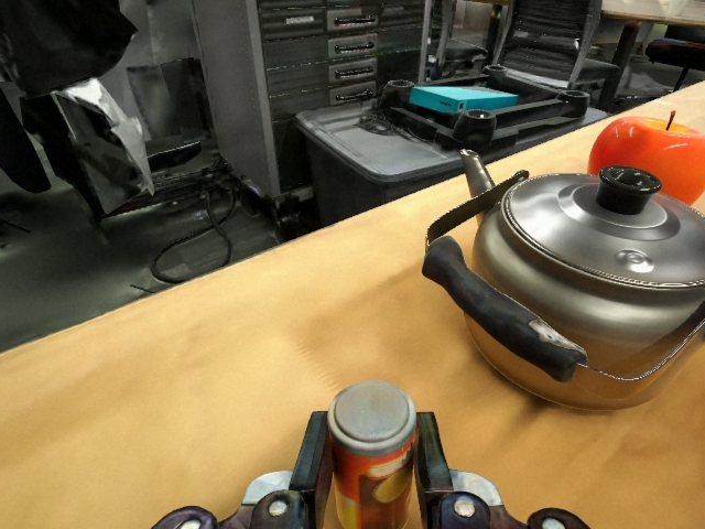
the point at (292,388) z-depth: 0.202 meters.
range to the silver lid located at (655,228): 0.164 meters.
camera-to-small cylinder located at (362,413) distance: 0.124 meters.
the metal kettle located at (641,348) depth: 0.154 meters.
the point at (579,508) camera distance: 0.157 meters.
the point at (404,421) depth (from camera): 0.121 meters.
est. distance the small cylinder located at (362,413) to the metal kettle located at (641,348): 0.114 meters.
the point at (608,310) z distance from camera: 0.154 meters.
